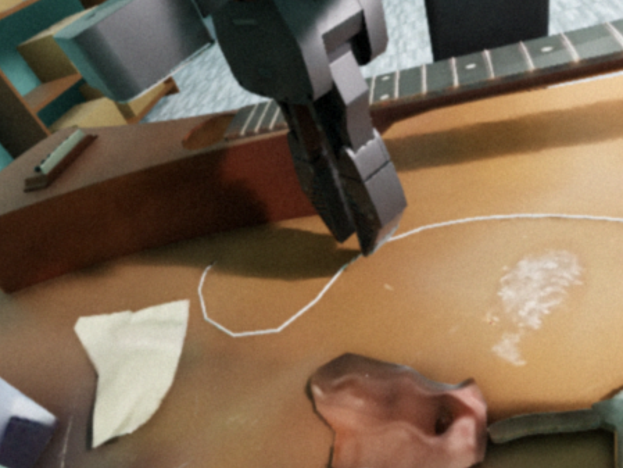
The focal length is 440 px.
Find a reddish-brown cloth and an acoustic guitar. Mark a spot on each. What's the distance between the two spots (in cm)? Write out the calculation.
Reddish-brown cloth: pixel (357, 399), depth ≈ 25.4 cm
Acoustic guitar: pixel (218, 156), depth ≈ 37.6 cm
Gap in the image plane ≈ 19.0 cm
Depth gap = 37.6 - 25.4 = 12.2 cm
Distance = sqrt(gap in the image plane^2 + depth gap^2) = sqrt(19.0^2 + 12.2^2) = 22.6 cm
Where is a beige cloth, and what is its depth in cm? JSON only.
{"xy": [131, 374], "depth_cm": 32.9}
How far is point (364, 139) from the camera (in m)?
0.253
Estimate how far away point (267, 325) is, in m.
0.327
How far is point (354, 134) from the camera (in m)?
0.247
